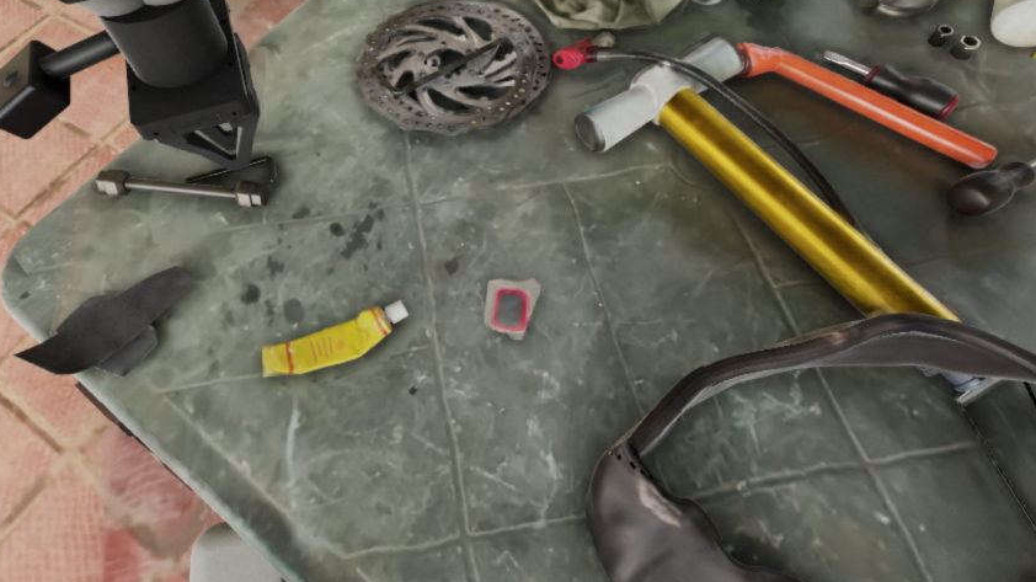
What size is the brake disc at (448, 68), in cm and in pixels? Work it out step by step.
Physical size ≈ 15.3 cm
Edge pixels: (358, 59), (533, 78)
Apparent size = √((533 − 358)² + (78 − 59)²) = 176 px
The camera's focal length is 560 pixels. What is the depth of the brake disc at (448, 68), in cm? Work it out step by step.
Distance = focal length × physical size / apparent size = 560 × 15.3 / 176 = 48.7 cm
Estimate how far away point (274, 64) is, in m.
0.497
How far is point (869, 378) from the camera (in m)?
0.340
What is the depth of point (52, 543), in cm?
97.2
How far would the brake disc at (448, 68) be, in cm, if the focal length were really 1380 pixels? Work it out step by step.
Distance = focal length × physical size / apparent size = 1380 × 15.3 / 176 = 120.0 cm
